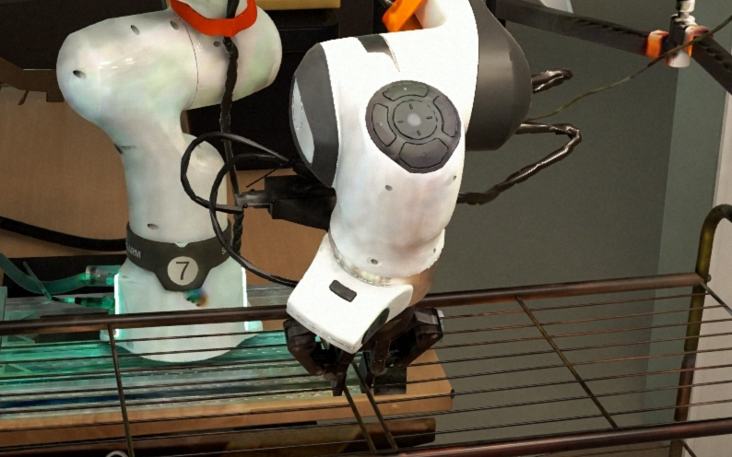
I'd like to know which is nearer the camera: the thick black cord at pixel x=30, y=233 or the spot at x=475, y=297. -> spot at x=475, y=297
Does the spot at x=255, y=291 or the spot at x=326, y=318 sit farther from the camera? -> spot at x=255, y=291
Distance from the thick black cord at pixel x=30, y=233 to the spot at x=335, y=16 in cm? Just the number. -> 58
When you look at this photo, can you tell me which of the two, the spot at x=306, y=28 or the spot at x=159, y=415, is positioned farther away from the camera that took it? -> spot at x=306, y=28
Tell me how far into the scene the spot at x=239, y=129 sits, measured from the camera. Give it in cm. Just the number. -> 239
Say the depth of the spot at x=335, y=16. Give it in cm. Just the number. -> 238
